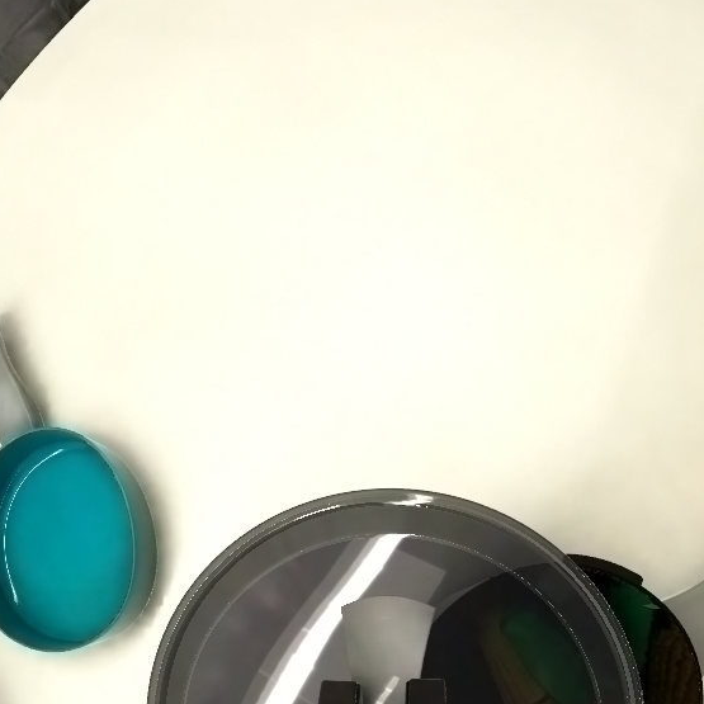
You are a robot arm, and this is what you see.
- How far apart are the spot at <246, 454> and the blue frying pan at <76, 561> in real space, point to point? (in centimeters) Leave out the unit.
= 11.2
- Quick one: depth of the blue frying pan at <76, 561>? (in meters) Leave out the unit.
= 0.277
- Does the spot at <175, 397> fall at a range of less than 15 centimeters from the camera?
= nope
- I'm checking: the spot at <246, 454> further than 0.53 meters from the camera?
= nope
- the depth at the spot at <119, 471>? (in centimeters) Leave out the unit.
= 26.7
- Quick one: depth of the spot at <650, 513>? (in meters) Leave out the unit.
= 0.249
